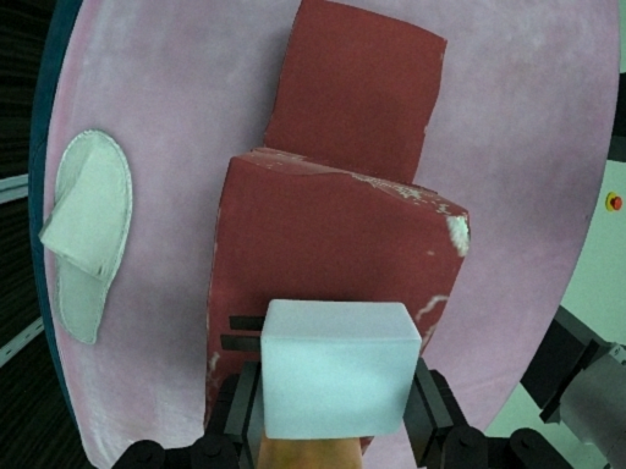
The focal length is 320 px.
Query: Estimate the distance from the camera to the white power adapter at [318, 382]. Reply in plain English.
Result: Looking through the camera, the white power adapter at [318, 382] is about 95mm away.
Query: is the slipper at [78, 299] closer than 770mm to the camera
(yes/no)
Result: yes
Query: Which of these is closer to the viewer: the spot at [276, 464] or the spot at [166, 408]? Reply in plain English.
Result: Weighing the spot at [276, 464] against the spot at [166, 408] for camera distance, the nearer is the spot at [276, 464].
